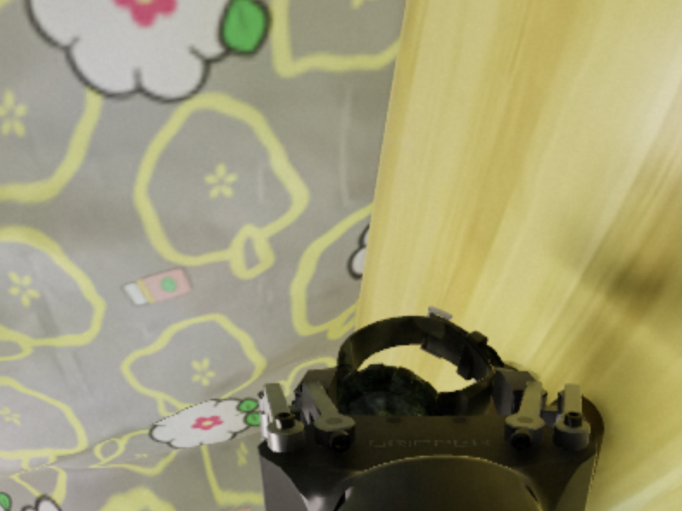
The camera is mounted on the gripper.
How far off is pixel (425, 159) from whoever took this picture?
Approx. 40.6 centimeters.
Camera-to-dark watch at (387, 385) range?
Approx. 17.5 centimeters.
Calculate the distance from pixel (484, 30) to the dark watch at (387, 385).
Approx. 25.8 centimeters.
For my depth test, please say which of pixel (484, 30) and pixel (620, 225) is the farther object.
Pixel (484, 30).
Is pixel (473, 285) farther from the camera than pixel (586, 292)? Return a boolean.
True
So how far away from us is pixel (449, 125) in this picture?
Approx. 36.0 centimeters.
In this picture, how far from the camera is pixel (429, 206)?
Approx. 42.0 centimeters.
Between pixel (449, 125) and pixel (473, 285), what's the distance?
Approx. 13.9 centimeters.
